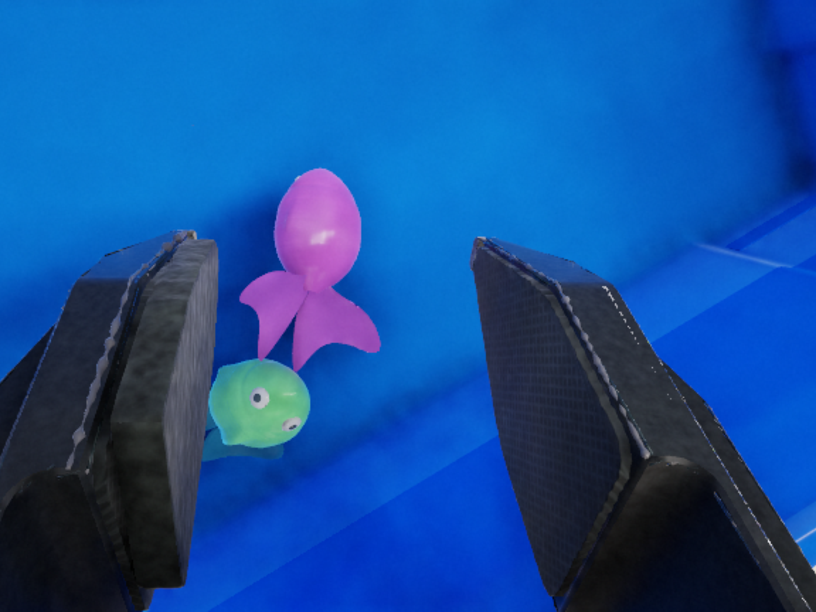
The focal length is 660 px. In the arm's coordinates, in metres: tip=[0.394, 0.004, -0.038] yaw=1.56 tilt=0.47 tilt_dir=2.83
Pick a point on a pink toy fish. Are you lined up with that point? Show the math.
Pink toy fish: at (312, 199)
Spot straight below the gripper: (336, 237)
Offset right in the picture ≈ -0.004 m
Offset up in the picture ≈ 0.006 m
Picture right, in the arm's axes = (cos(yaw), sin(yaw)) = (cos(1.56), sin(1.56)) = (0.011, 1.000)
Picture up, in the arm's axes = (-sin(yaw), cos(yaw)) = (-1.000, 0.011)
Move = offset right * picture right + offset up * picture up = -0.004 * (0.011, 1.000) + 0.006 * (-1.000, 0.011) = (-0.006, -0.004) m
New position = tip + move = (0.394, 0.004) + (-0.006, -0.004) = (0.388, 0.000) m
Distance to move = sqrt((-0.006)^2 + (-0.004)^2) = 0.007 m
Lined up (within 0.02 m)? 0.007 < 0.02, so yes
